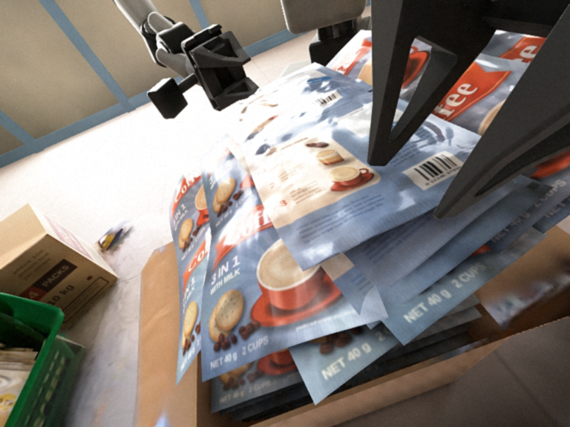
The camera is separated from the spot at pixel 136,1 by 17.4 inches.
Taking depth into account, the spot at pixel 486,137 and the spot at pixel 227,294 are 6.3 inches apart.
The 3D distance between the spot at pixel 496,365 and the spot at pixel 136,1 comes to 32.9 inches.
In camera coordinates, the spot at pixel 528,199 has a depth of 5.3 inches.
